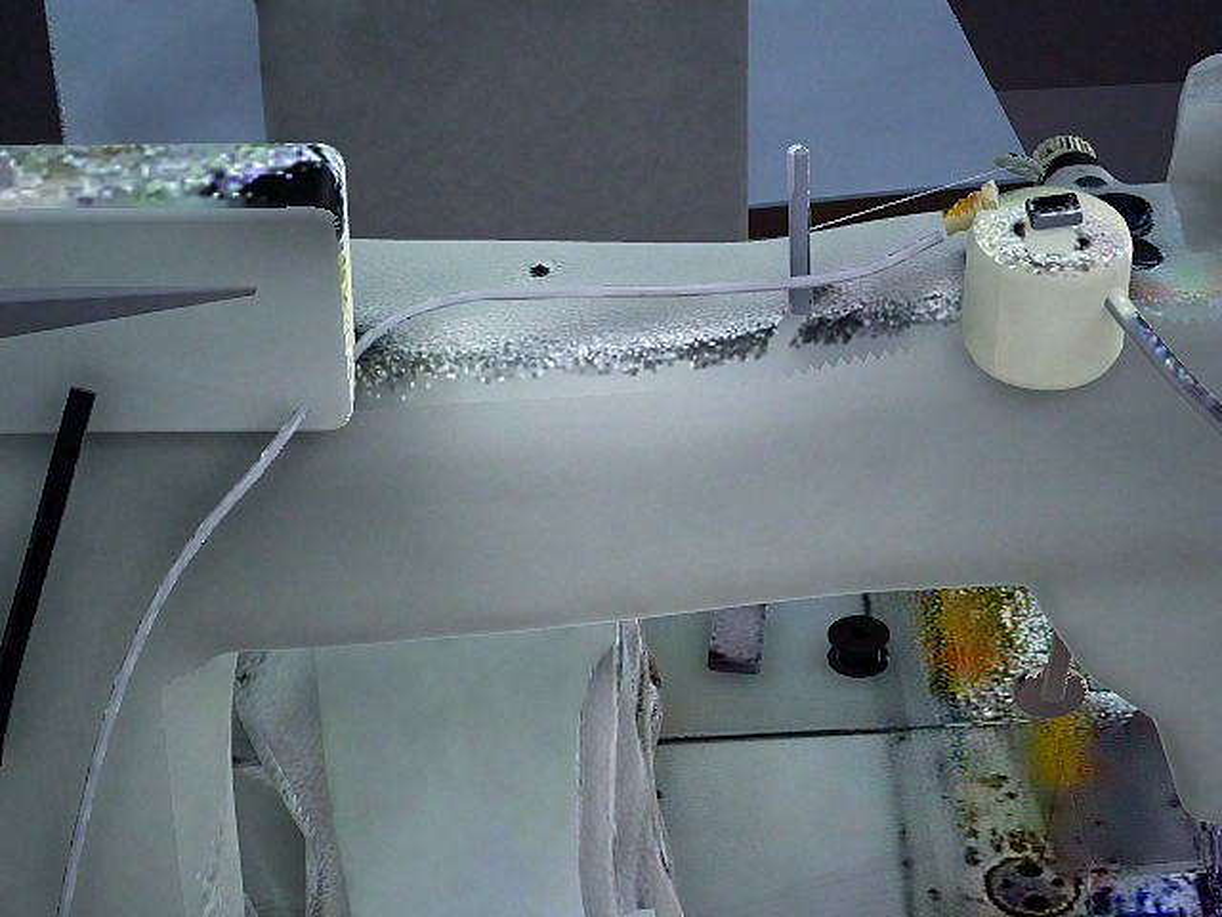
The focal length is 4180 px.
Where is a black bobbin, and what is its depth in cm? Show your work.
Location: (863, 661)
Edges: (832, 646), (885, 646)
Size in the image = 885 - 832 = 53 px
Physical size ~ 1.5 cm
Depth = focal length * physical size / size in the image = 4180 * 1.5 / 53 = 118.3 cm
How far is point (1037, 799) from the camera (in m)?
1.143
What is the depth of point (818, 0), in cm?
209.3
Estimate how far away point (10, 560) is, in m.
0.948
